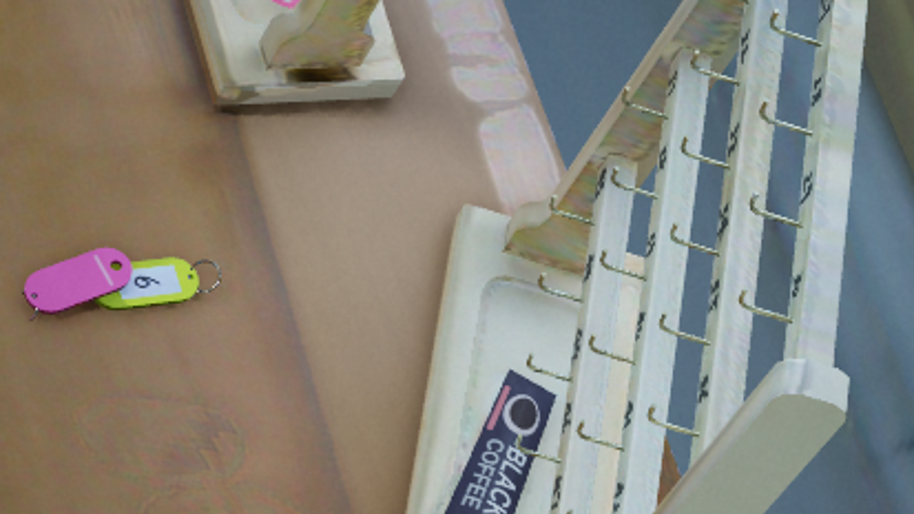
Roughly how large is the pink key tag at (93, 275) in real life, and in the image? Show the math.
Actual size ~ 4.9 cm
Opposite edges: (26, 299), (130, 262)
Size in pixels = sqrt((130 - 26)**2 + (299 - 262)**2) = 110 px
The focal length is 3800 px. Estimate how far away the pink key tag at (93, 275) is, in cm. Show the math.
Distance from the camera = focal length * actual size / size in pixels = 3800 * 4.9 / 110 = 169.3 cm
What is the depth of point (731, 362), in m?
1.397
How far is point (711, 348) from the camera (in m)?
1.401
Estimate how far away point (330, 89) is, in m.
1.731
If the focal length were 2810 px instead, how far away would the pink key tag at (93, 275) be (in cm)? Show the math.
Distance from the camera = focal length * actual size / size in pixels = 2810 * 4.9 / 110 = 125.2 cm
